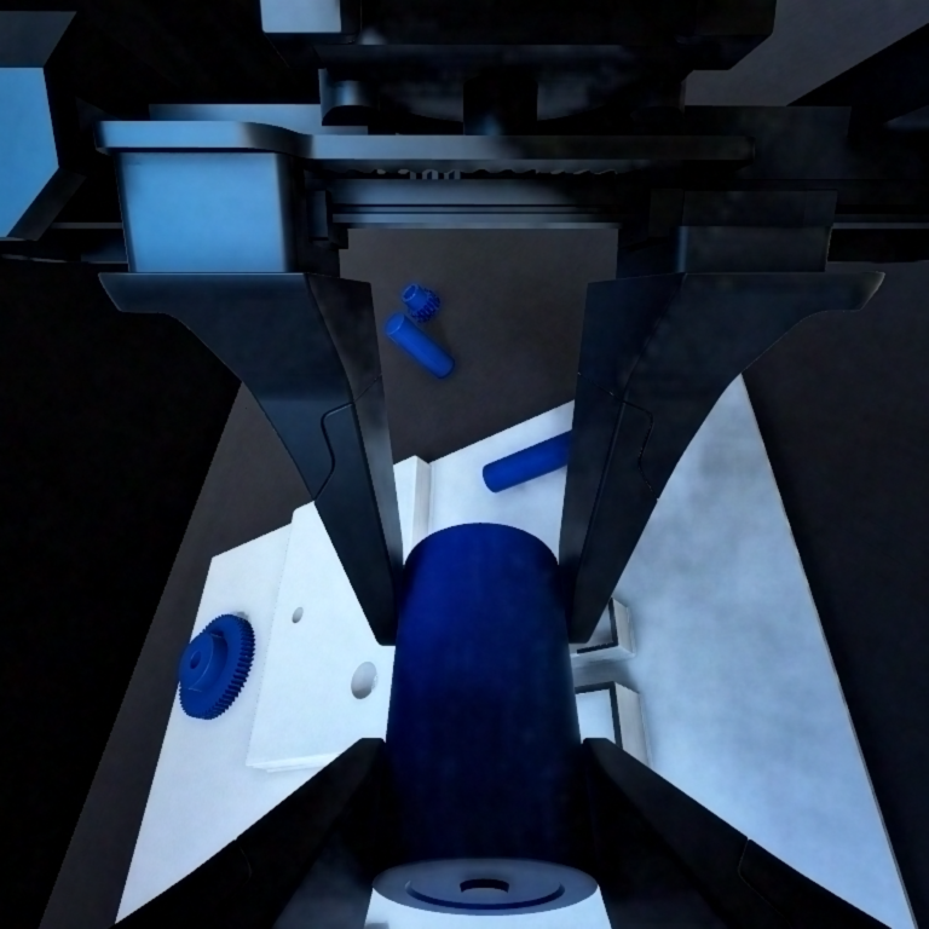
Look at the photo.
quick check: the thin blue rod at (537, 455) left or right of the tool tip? Right
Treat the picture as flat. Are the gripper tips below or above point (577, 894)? Above
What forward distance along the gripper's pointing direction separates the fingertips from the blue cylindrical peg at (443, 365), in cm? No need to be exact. Approximately 29cm
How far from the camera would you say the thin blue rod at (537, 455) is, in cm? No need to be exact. Approximately 28cm
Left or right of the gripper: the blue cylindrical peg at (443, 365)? Left
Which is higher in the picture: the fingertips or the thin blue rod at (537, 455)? The thin blue rod at (537, 455)
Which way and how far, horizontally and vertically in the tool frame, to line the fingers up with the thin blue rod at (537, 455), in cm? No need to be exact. 3cm right and 4cm up
